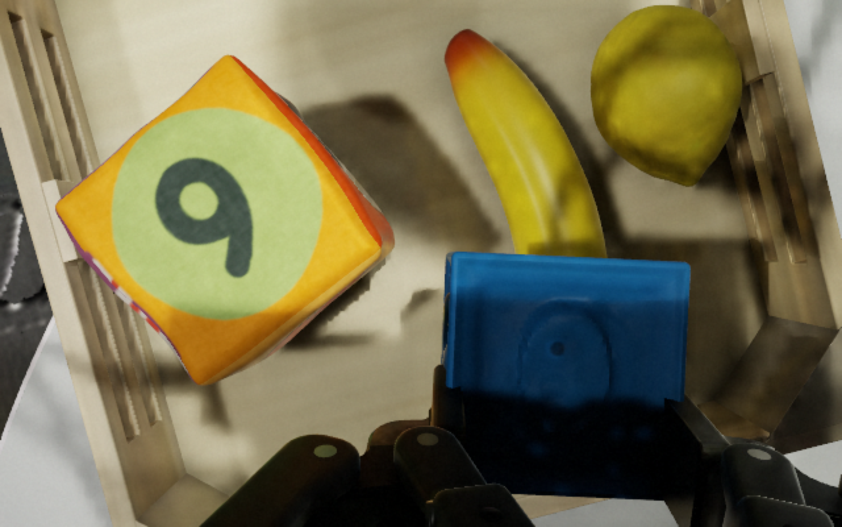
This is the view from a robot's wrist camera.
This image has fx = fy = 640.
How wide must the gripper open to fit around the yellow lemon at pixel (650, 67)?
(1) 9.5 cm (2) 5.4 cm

2

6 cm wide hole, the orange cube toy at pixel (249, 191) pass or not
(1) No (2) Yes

1

